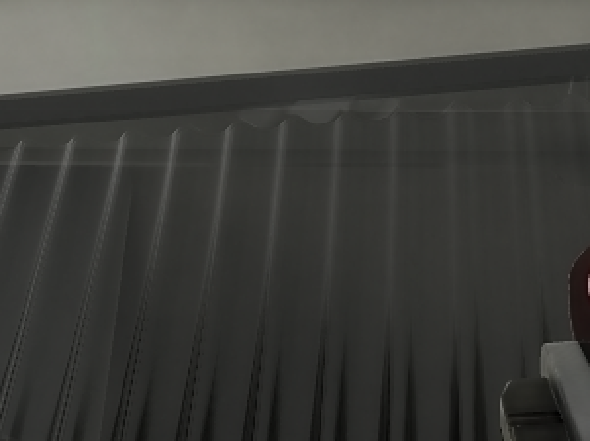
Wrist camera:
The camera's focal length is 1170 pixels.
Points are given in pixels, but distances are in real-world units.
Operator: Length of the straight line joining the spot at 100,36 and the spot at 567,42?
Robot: 4.2 inches.
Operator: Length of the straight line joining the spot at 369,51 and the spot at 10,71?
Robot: 3.2 inches.
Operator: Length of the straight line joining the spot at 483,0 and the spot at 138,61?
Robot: 3.2 inches.
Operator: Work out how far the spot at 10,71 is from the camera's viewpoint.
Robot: 10.6 inches.
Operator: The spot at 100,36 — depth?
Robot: 10.9 inches.
